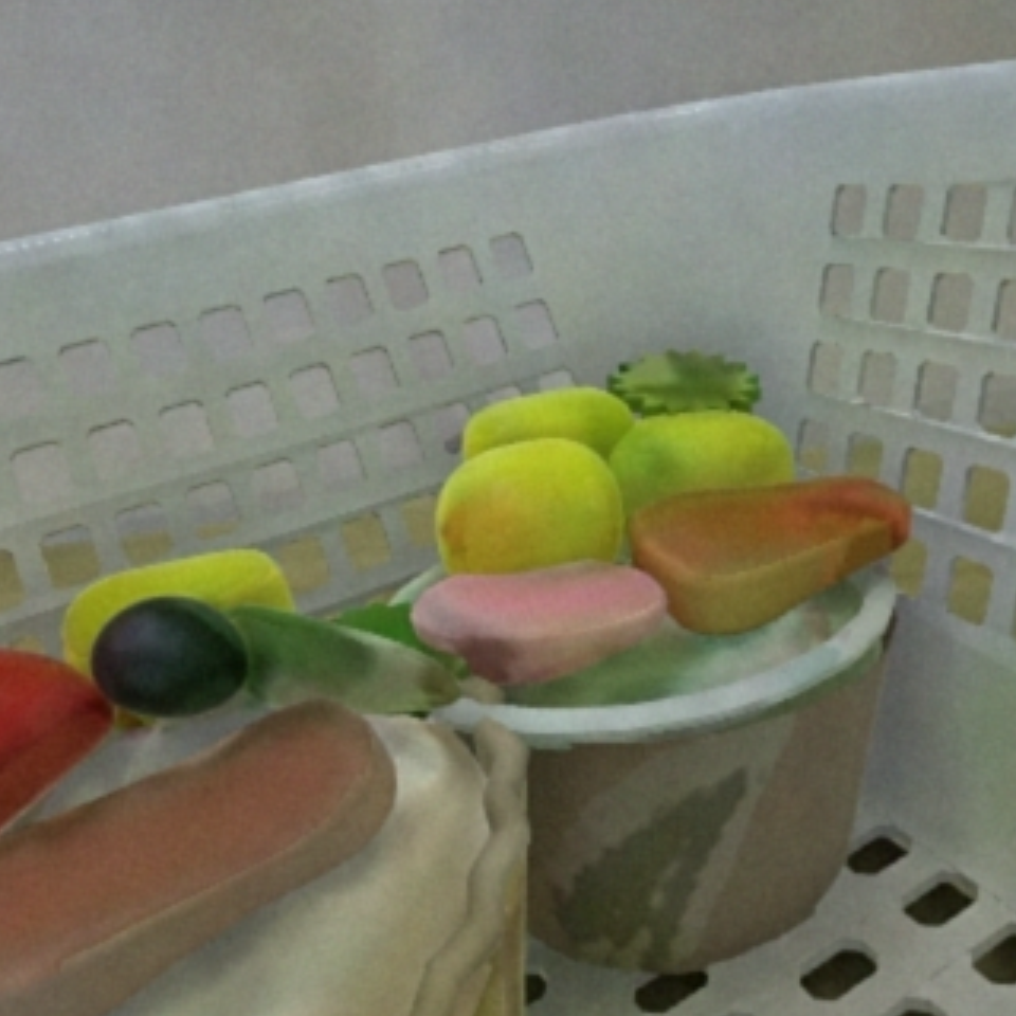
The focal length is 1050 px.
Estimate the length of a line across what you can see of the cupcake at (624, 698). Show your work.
Actual size ≈ 8.2 cm
Edge pixels: (569, 958), (698, 351)
Size in the image = sqrt((698 - 569)^2 + (958 - 351)^2) = 621 px
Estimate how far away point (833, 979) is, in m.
0.13
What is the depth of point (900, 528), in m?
0.13
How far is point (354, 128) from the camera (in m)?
0.30
